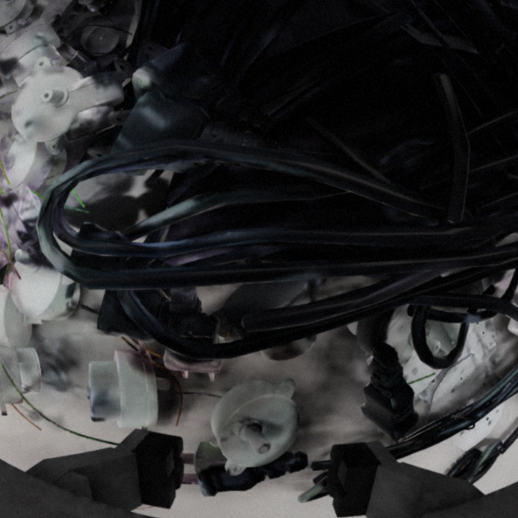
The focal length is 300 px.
Determine if the end effector, advanced 0.92 in along its pointing direction, would still be short of the surface at (76, 332). Answer yes or no.
yes
to point at the surface at (76, 332) how must the gripper move in left right and up down
Round it. Tell me briefly.
4 in left and 1 in up in the gripper's frame.
